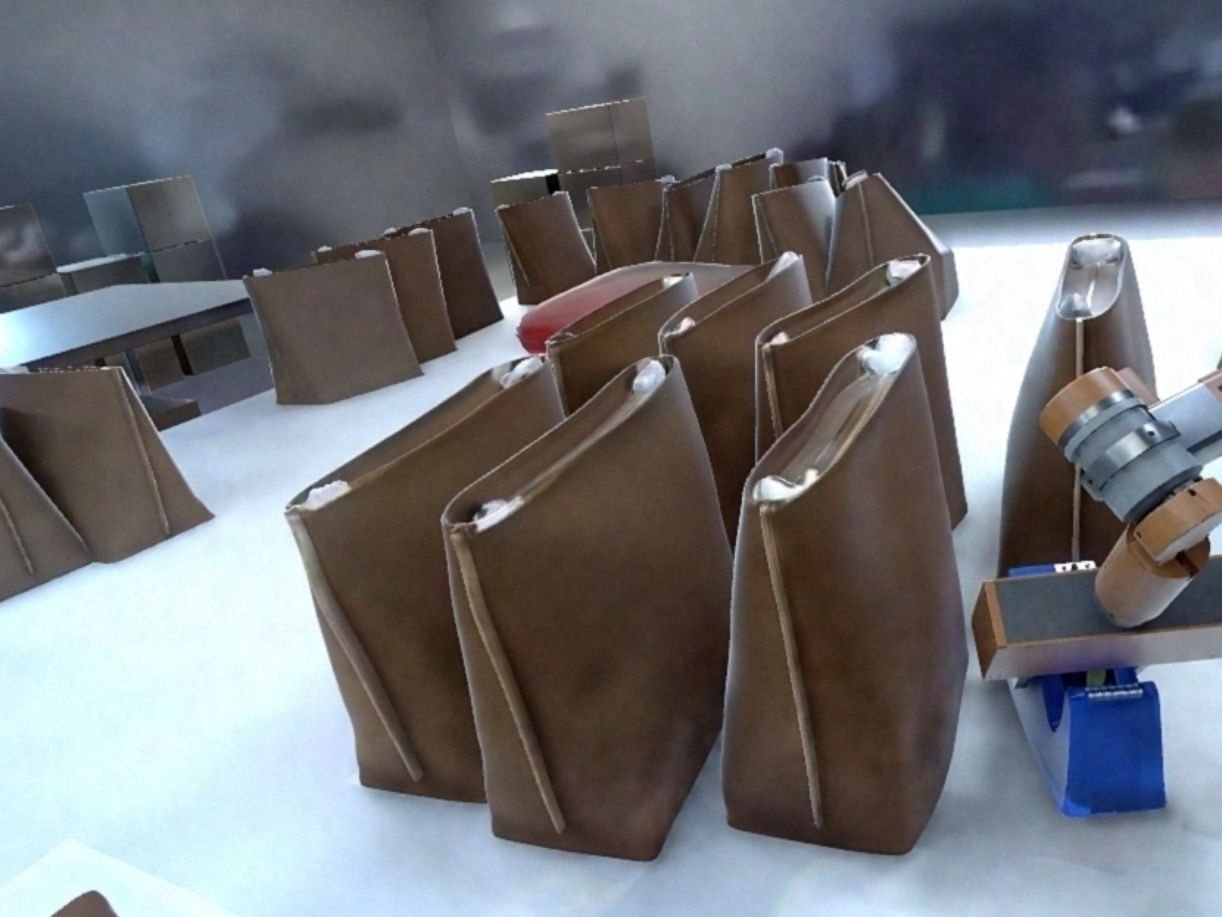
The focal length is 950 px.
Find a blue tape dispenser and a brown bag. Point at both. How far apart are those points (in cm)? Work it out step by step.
Blue tape dispenser: pixel (1079, 736), depth ≈ 62.5 cm
Brown bag: pixel (100, 474), depth ≈ 136.0 cm
Difference across the image ≈ 111.3 cm
Depth difference = 136.0 - 62.5 = 73.5 cm
Straight-line distance = √(difference across the image² + depth difference²) = √(111.3² + 73.5²) = 133.4 cm
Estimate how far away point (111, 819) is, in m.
0.830
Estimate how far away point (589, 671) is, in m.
0.624
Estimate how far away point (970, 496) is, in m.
1.148
